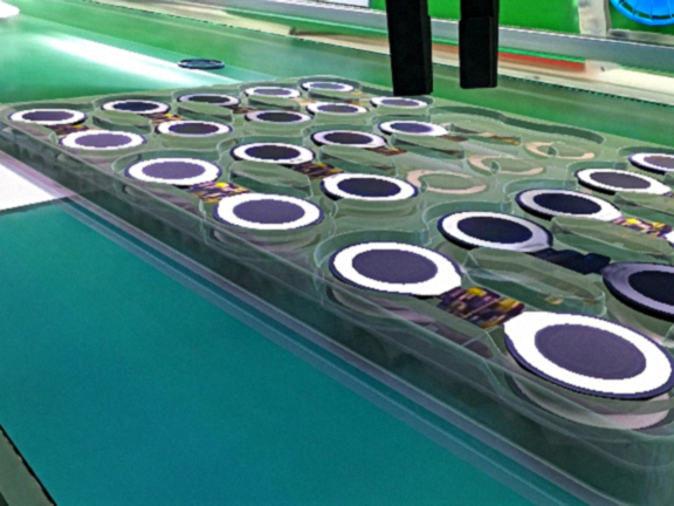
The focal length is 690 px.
* **nearest pick (the spot at pixel (291, 5), the spot at pixel (150, 176)):** The spot at pixel (150, 176).
* **which nearer the spot at pixel (207, 49) vs the spot at pixel (563, 34):** The spot at pixel (563, 34).
* **farther-by the spot at pixel (62, 7) vs the spot at pixel (109, 32):** 383 mm.
* **camera-to-spot at pixel (579, 171) distance:** 350 mm.
* **3D distance between the spot at pixel (62, 7) and the spot at pixel (150, 176):** 1402 mm.
